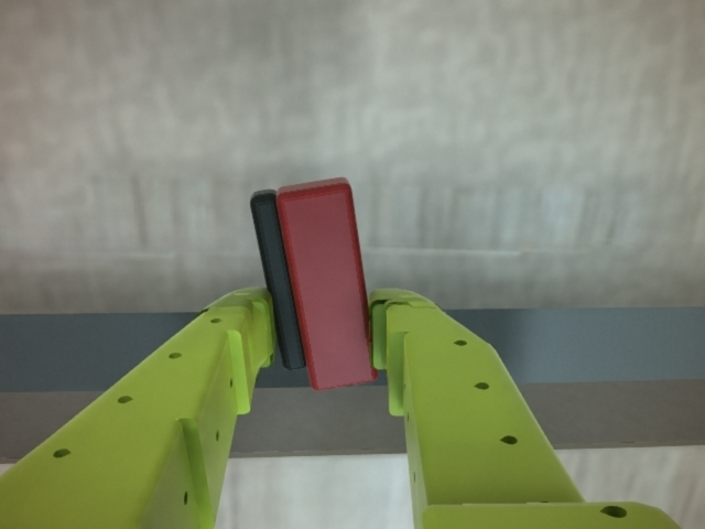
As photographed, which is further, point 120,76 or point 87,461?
point 120,76

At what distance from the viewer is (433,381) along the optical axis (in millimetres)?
79

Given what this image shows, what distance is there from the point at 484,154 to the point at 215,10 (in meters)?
0.066

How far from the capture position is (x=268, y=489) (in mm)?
130

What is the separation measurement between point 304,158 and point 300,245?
5.4 cm

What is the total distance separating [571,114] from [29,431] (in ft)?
0.434

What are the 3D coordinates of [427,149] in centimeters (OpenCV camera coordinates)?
(1.7, -2.6, 15.2)

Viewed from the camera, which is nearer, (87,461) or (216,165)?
(87,461)

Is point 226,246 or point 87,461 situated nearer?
point 87,461

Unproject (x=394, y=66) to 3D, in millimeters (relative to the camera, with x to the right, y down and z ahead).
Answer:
(9, -43, 145)

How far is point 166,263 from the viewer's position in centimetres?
15.9

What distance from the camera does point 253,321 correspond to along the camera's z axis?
9.9cm

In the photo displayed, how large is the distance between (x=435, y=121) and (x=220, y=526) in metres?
0.096

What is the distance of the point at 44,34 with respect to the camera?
0.452 feet

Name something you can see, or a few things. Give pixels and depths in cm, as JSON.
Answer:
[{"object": "red block", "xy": [329, 283], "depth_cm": 10.4}]

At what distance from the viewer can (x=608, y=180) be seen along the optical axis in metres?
0.158

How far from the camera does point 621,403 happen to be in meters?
0.146

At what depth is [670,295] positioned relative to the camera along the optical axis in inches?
6.73
